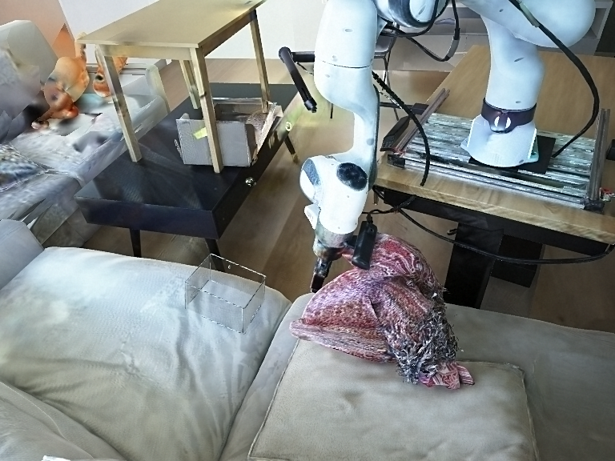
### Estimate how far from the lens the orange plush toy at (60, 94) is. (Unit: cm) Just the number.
226.0

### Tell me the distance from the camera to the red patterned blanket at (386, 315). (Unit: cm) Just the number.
92.1

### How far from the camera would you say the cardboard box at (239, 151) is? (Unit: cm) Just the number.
171.8

